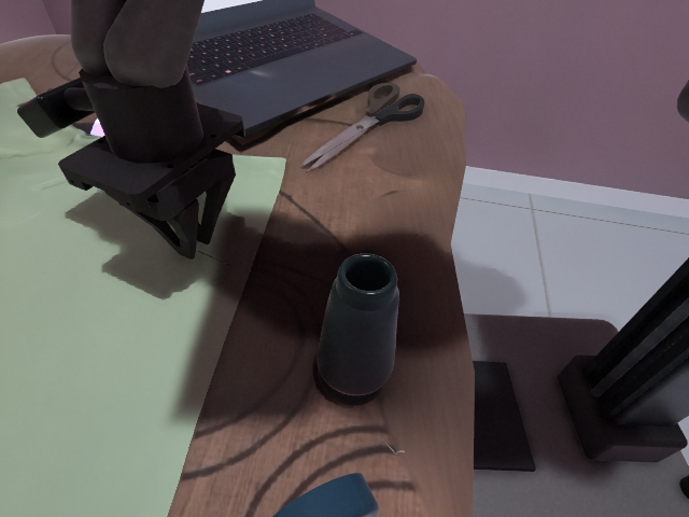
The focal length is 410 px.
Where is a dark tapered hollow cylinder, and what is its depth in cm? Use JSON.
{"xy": [366, 298], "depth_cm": 19.1}
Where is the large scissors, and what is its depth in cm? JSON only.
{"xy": [383, 115], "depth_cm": 49.4}
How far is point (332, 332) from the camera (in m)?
0.217
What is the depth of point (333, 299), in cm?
20.6
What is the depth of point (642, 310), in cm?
57.3
